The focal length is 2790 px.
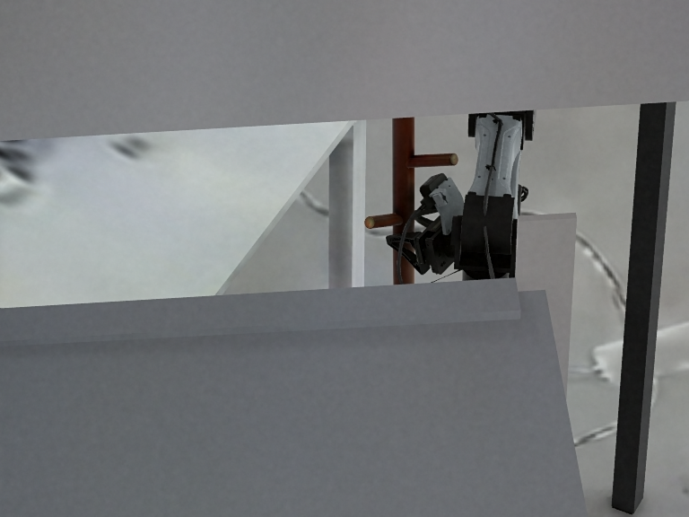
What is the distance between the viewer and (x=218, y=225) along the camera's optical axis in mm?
4285

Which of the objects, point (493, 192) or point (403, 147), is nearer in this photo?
point (493, 192)

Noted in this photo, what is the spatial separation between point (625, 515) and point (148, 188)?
1.080 metres

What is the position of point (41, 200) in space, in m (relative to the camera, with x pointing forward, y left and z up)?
(4.333, 0.470, 0.090)

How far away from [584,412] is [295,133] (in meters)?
0.901

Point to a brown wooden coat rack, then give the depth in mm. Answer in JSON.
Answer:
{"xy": [404, 193], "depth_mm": 4148}

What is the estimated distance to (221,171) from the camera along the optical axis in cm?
437.8

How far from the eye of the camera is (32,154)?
4414 mm

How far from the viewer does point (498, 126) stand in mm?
3841

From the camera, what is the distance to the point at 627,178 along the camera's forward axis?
18.011ft

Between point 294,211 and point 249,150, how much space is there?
101.9cm

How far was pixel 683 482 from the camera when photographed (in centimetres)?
488.8

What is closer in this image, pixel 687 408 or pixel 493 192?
pixel 493 192

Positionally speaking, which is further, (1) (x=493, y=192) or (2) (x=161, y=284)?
(2) (x=161, y=284)

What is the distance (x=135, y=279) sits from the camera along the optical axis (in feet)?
13.772

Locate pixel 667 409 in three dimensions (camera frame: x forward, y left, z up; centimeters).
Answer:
(501.9, -58.0, -27.2)

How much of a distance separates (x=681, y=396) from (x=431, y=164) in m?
1.149

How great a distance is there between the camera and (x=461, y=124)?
18.434 ft
